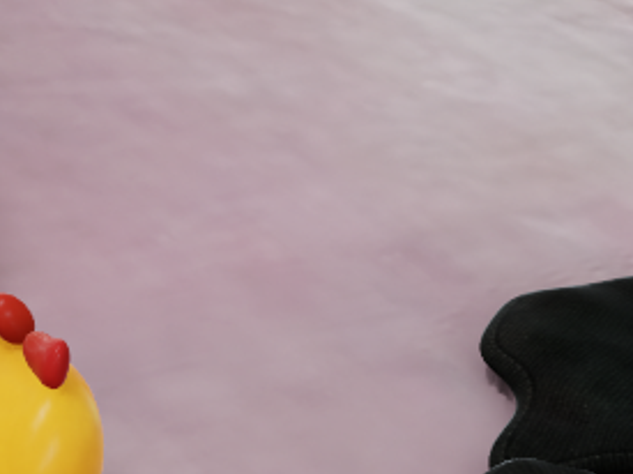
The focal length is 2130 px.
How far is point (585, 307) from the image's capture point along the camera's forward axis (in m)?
0.59

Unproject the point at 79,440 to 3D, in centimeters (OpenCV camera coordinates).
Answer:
(-4.9, 4.2, 44.3)

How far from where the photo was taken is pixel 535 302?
597 mm

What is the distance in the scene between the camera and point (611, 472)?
1.735 ft

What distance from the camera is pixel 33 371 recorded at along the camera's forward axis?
0.45 m

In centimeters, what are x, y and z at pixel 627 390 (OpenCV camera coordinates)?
(8.1, 4.0, 55.6)

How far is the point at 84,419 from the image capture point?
0.45 m

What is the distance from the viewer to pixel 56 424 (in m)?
0.44

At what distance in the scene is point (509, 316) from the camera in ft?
1.93

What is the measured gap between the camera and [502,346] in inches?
22.55

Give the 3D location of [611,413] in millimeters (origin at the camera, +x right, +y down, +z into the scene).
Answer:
(75, 45, 545)

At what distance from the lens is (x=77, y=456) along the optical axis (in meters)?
0.44
